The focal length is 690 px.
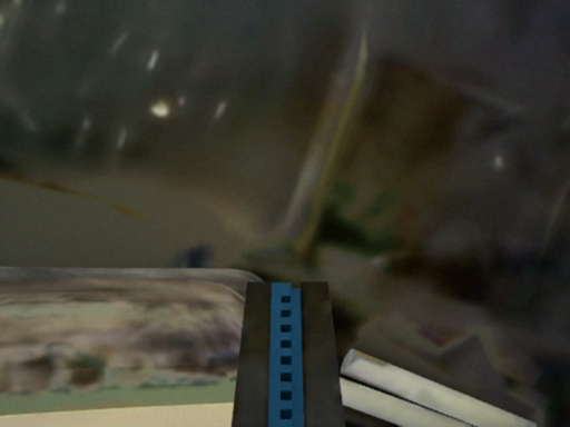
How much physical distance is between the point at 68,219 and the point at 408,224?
196mm

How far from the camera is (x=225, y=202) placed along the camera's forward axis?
38.3 centimetres

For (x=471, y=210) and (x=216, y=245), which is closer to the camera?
(x=216, y=245)

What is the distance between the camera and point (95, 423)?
0.713 feet

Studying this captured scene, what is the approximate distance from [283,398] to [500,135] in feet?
1.100

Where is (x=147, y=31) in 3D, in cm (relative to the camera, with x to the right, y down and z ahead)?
(-7.1, -9.4, 35.4)

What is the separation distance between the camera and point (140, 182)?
36.9 centimetres

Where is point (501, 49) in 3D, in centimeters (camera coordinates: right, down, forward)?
(12.9, -9.8, 40.8)

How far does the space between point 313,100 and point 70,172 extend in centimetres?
13.7

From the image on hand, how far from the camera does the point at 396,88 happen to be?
1.300ft

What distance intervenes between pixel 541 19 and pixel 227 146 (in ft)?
0.670

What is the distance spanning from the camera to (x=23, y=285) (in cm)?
22.9

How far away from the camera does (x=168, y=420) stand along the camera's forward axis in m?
0.224

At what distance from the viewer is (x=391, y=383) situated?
42.1 centimetres

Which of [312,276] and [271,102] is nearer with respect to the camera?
[271,102]

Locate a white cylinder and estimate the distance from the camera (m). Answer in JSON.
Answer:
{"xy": [409, 390], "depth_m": 0.426}

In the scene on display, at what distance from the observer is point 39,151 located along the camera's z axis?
35.2cm

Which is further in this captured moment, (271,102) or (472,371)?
(472,371)
